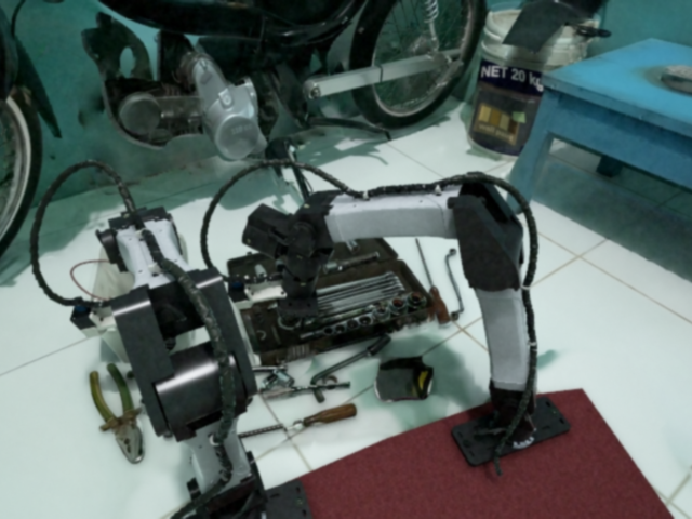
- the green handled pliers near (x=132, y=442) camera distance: 75.9 cm.
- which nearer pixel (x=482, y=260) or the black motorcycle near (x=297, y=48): Pixel (x=482, y=260).
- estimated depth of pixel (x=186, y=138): 147.9 cm.
